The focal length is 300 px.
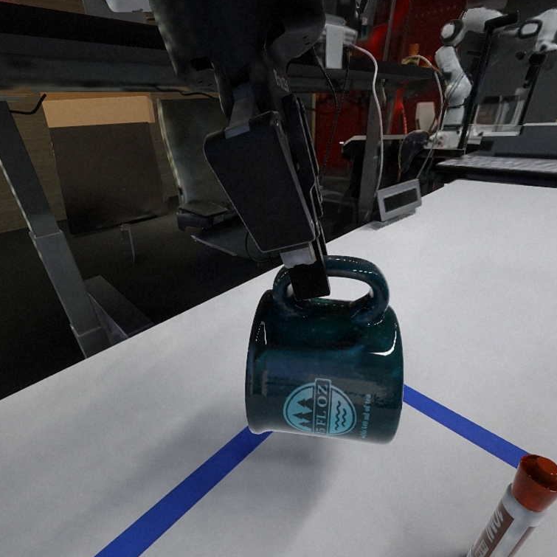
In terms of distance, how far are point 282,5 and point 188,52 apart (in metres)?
0.041

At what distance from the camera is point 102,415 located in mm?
324

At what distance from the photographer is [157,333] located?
0.448m

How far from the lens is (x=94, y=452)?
0.287 meters

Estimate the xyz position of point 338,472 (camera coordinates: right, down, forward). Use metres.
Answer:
(0.053, 0.170, 0.261)

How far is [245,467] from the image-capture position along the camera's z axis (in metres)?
0.268

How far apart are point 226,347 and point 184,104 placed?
133.2 cm

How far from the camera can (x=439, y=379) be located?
0.346m

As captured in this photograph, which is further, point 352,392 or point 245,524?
point 245,524

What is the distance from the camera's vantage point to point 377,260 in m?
0.631

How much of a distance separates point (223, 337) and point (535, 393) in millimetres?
376

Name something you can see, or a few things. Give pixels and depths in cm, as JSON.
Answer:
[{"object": "marker", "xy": [500, 526], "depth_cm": 16.8}, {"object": "dark teal mug", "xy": [337, 348], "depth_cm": 17.7}]

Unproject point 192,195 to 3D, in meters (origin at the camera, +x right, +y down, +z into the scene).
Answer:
(-0.387, -0.373, 1.346)

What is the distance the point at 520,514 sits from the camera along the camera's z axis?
15.5 centimetres

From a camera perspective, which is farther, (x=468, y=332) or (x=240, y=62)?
(x=468, y=332)

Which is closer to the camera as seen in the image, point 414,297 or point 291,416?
point 291,416

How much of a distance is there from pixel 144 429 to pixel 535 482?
1.026 ft

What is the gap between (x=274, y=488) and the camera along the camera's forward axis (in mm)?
252
